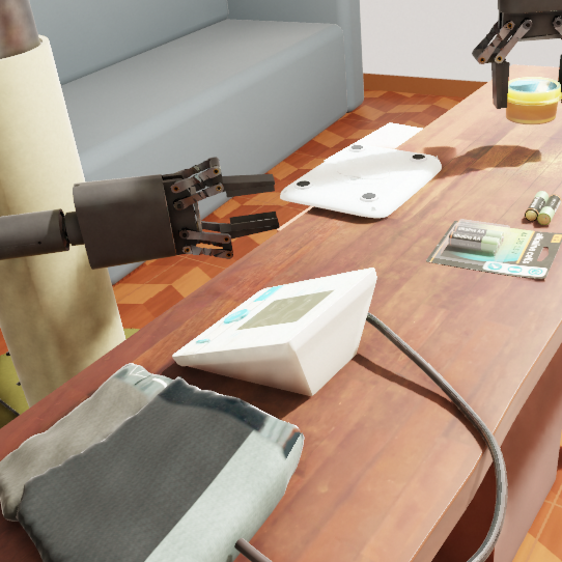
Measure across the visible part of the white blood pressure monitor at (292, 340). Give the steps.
Real size ≈ 15.0 cm
Edges: (177, 363), (363, 327)
Size in pixels = √((363 - 177)² + (363 - 327)²) = 189 px
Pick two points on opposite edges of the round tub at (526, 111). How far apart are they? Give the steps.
Real size ≈ 6.0 cm
Edges: (506, 111), (556, 113)
Size in pixels = √((556 - 506)² + (113 - 111)²) = 50 px
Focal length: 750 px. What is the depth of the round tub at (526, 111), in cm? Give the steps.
Distance from the camera = focal length · real size / size in pixels = 750 · 6.0 / 50 = 90.0 cm
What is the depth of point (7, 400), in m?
1.282
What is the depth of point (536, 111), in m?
0.892
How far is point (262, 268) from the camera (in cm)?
73.4
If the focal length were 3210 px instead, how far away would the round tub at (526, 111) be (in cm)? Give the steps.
Distance from the camera = focal length · real size / size in pixels = 3210 · 6.0 / 50 = 385.2 cm
